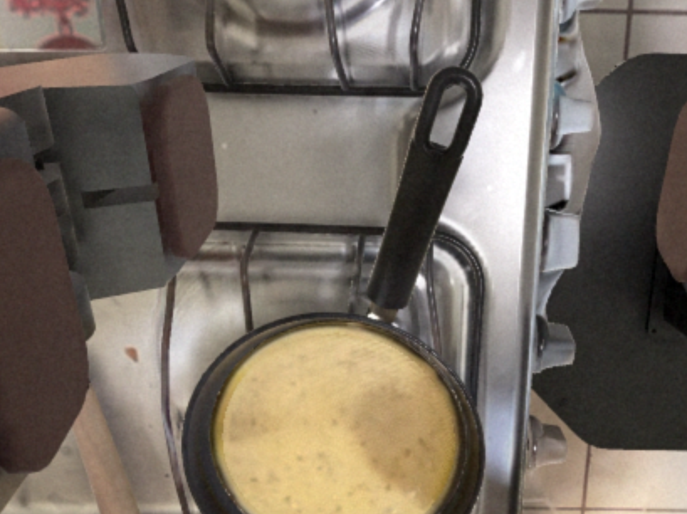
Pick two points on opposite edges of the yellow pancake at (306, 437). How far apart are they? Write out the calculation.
Physical size ≈ 12.2 cm
Edges: (210, 437), (466, 437)
Size in the image = 466 − 210 = 256 px
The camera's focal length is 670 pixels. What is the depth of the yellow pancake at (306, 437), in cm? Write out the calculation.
Distance = focal length × physical size ÷ size in the image = 670 × 12.2 ÷ 256 = 31.9 cm
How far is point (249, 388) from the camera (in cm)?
31.4
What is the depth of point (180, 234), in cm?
11.6
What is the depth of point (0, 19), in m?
0.274
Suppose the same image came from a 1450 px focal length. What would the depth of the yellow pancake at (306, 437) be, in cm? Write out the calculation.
Distance = focal length × physical size ÷ size in the image = 1450 × 12.2 ÷ 256 = 69.1 cm
